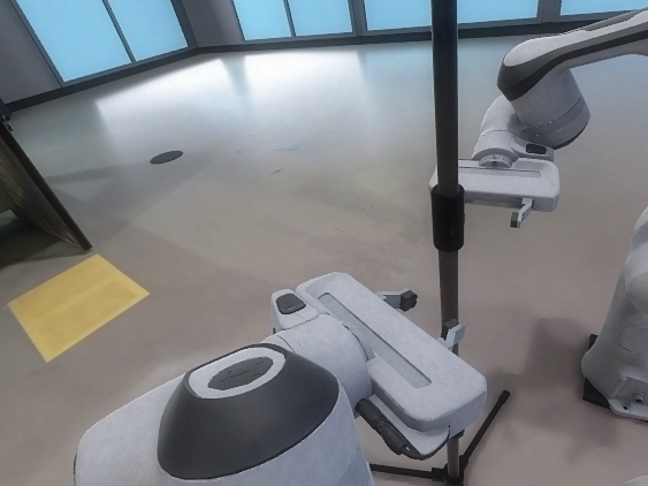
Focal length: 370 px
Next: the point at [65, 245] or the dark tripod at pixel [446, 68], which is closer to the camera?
dark tripod at pixel [446, 68]
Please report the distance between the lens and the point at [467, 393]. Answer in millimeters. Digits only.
267
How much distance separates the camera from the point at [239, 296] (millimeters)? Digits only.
1217
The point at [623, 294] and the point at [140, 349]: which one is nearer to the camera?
point at [623, 294]
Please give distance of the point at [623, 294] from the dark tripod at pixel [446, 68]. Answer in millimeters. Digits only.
617
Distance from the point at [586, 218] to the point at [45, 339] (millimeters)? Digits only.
1760
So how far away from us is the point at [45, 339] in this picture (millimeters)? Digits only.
1264
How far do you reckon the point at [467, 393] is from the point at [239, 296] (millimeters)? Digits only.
1018
